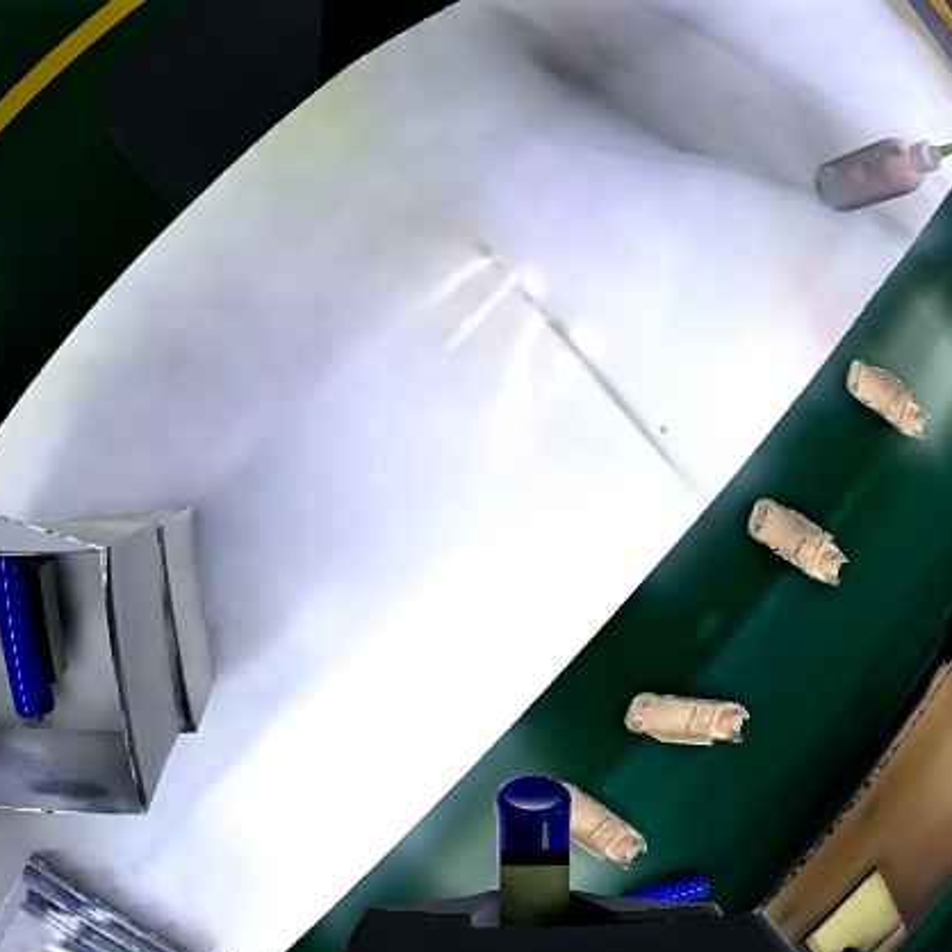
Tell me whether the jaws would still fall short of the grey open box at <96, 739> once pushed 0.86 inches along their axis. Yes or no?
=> yes
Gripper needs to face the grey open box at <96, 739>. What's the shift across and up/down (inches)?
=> 6.9 inches left, 1.2 inches up
